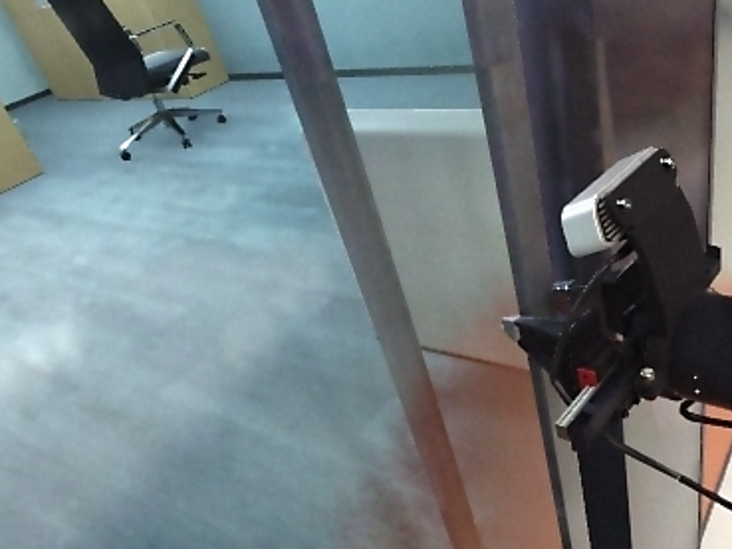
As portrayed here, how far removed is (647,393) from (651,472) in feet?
1.46

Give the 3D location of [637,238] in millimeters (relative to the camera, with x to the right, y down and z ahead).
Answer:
(126, -16, 275)

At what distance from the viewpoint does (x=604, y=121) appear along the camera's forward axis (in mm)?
418

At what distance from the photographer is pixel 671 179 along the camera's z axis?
296 mm

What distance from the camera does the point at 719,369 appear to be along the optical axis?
0.908 ft

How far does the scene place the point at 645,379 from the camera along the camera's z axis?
294 millimetres

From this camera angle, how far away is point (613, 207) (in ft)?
0.89

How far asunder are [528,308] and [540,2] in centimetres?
19.1

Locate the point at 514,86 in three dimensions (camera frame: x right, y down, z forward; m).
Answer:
(0.079, -0.094, 0.322)

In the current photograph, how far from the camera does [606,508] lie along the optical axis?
638 mm

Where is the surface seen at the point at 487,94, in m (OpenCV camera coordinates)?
(0.062, -0.086, 0.310)

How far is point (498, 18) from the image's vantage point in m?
0.30

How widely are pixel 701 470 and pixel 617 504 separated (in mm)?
375

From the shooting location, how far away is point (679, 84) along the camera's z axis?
0.53 m

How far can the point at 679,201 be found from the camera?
0.30 metres
